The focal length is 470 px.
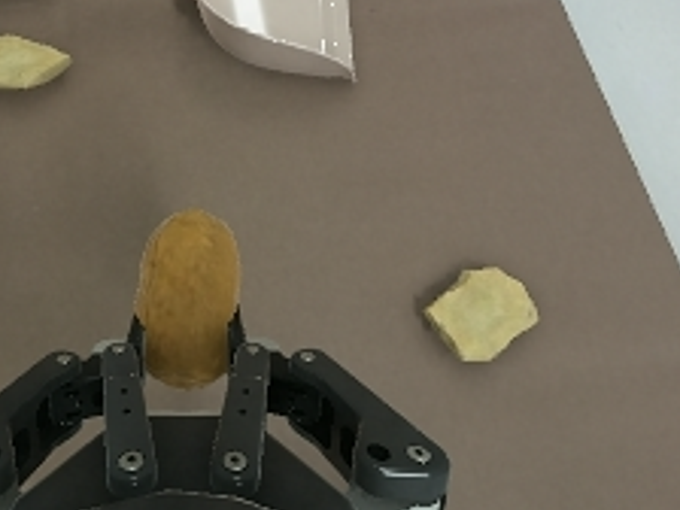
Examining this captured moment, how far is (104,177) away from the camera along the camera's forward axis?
36.4cm

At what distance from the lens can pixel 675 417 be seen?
456 mm

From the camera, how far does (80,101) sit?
14.58 inches

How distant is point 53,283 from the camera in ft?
1.097

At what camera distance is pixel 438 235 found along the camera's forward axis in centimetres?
43.8

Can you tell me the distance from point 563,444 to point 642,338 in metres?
0.107

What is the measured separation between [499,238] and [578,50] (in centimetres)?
21.8

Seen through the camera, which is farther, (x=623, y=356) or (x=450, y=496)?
(x=623, y=356)

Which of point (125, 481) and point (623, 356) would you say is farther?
point (623, 356)

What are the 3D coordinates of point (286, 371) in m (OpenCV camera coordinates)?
(-0.022, 0.039, 0.173)

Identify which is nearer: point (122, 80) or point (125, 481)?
point (125, 481)

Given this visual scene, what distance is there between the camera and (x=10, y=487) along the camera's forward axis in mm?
109

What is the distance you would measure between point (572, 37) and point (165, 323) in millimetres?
507

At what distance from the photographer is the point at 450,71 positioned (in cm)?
48.2

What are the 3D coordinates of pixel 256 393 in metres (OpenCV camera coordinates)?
(-0.028, 0.040, 0.145)

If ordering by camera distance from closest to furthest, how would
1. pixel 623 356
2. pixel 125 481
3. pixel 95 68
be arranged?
1. pixel 125 481
2. pixel 95 68
3. pixel 623 356

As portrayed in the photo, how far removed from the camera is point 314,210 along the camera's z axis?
0.412 metres

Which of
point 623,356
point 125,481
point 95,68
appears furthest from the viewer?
point 623,356

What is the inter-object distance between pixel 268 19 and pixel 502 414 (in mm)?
386

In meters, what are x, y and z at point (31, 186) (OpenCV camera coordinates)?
(-0.264, -0.057, 0.343)

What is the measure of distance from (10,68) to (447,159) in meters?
0.398

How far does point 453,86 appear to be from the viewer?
1.571 feet

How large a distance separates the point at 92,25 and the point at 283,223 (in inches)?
10.68
